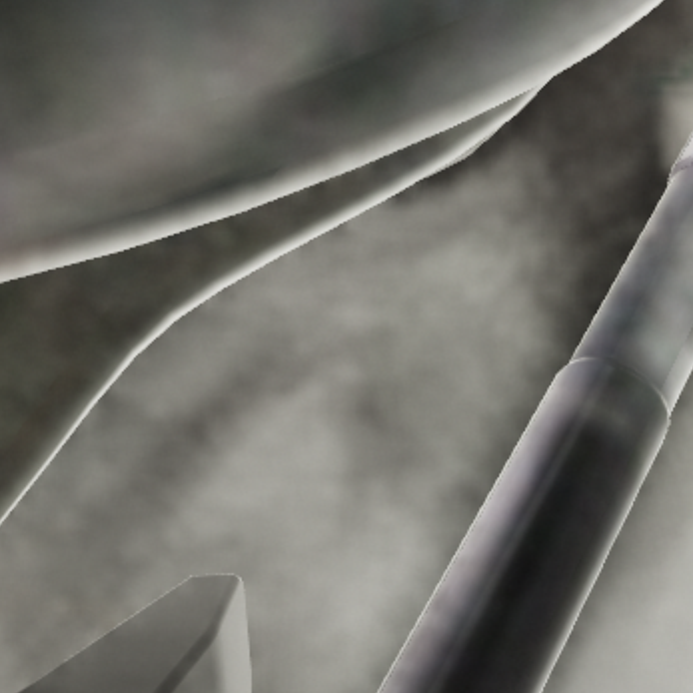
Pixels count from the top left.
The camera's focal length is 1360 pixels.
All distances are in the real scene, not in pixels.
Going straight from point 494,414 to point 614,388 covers 1.8 centimetres.
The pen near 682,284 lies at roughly 13.9 centimetres from the camera.
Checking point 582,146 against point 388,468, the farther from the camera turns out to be point 582,146.
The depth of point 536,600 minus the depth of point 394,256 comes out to -4.2 centimetres.
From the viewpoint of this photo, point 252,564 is 13.5 centimetres away.
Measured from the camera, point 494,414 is 14.4 centimetres away.
